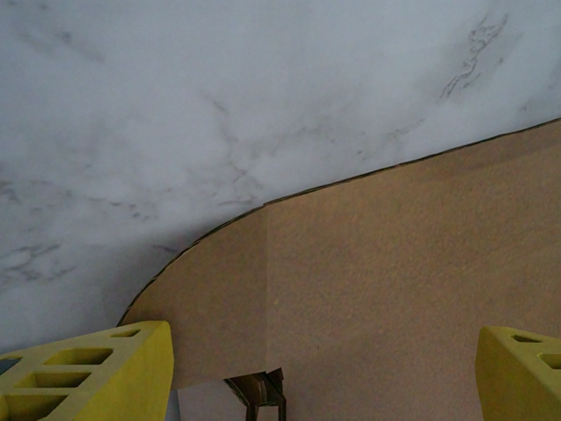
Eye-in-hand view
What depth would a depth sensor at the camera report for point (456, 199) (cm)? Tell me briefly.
The distance between the lens and point (456, 199) is 19.4cm.
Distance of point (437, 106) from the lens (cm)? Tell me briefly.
The depth of point (437, 106) is 25.5cm.
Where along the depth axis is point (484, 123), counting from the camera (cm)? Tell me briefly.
The distance between the lens and point (484, 123) is 27.5cm.
